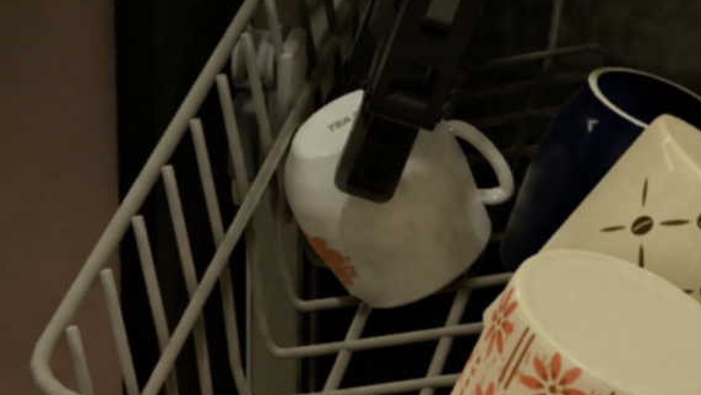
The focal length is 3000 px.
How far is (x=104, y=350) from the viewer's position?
4.647ft

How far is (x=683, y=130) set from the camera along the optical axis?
1.035 metres

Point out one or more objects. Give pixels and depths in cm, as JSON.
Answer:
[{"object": "dishwasher rack", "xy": [267, 57], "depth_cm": 113.1}]

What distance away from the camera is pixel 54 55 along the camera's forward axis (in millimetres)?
1355

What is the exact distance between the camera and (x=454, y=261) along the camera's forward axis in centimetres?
110.9

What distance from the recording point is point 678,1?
1.820 metres

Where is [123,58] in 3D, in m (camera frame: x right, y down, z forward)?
(-0.102, -0.062, 1.343)

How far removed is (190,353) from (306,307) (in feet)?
1.123

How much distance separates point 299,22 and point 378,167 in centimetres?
16.1

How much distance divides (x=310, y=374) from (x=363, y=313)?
0.935 feet

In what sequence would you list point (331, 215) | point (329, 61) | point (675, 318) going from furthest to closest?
point (329, 61) → point (331, 215) → point (675, 318)

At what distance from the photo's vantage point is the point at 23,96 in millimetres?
1368

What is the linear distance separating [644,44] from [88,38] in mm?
573

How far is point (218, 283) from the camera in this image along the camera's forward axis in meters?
1.506

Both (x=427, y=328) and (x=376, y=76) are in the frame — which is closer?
(x=376, y=76)

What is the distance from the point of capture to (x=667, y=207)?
996mm

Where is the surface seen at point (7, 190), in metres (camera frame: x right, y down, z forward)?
(-0.158, -0.003, 1.391)

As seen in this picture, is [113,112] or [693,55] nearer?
[113,112]
